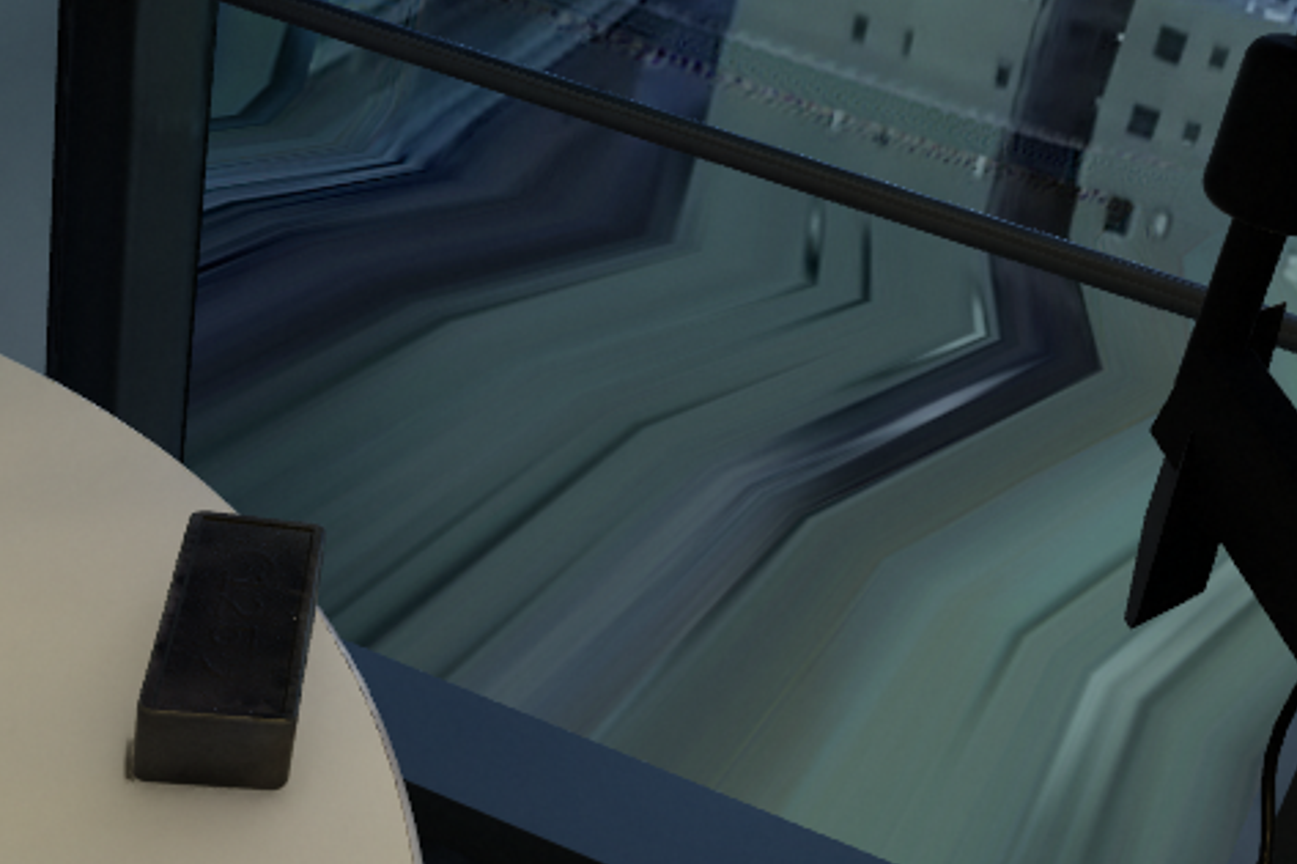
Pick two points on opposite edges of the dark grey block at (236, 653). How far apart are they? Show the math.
Real span ~ 5.1 cm
Endpoints: (153, 640), (306, 664)
Span in pixels = sqrt((306 - 153)**2 + (664 - 640)**2) = 155 px
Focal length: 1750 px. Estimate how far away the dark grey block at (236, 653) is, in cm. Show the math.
Depth = focal length * real span / span in pixels = 1750 * 5.1 / 155 = 57.6 cm
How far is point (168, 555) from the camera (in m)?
0.683
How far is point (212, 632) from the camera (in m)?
0.599
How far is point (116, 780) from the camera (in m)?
0.565
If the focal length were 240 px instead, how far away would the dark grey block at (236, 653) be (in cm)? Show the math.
Depth = focal length * real span / span in pixels = 240 * 5.1 / 155 = 7.9 cm
